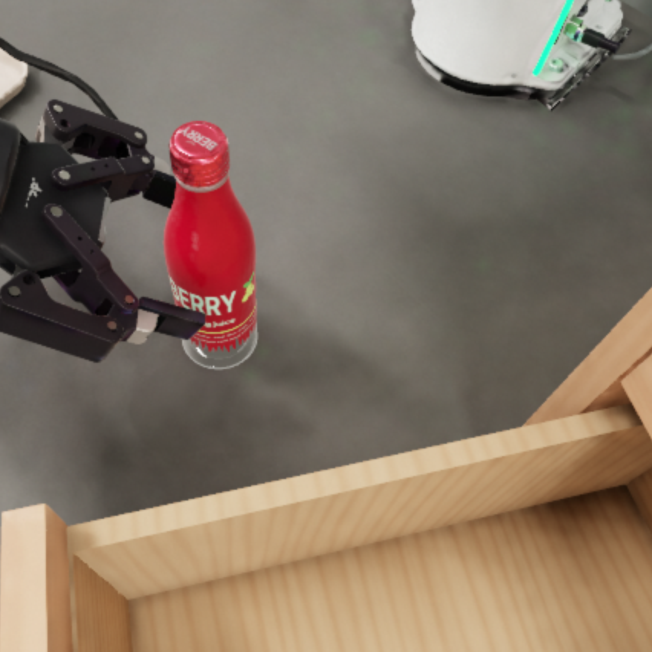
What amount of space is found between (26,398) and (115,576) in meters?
0.181

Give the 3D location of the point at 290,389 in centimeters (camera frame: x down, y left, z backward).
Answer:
(4.4, 2.6, -43.5)

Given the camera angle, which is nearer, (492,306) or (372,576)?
(372,576)

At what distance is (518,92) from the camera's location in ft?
2.002

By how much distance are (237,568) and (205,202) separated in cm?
19.2

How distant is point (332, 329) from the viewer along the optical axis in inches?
18.23

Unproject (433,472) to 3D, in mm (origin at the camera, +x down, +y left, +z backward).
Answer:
(60, -44, -264)

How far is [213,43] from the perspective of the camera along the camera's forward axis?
632 mm

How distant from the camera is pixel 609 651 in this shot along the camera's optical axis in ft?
1.136

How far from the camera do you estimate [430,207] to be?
0.534m

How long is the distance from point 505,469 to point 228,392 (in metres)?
0.203

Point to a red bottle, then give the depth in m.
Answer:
(208, 218), 0.318 m

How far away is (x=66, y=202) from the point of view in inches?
12.86

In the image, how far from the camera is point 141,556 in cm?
26.3

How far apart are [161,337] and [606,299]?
0.337 metres

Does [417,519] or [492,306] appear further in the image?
[492,306]

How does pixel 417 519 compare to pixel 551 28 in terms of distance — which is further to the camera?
pixel 551 28

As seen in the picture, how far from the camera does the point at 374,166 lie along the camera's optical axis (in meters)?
0.555
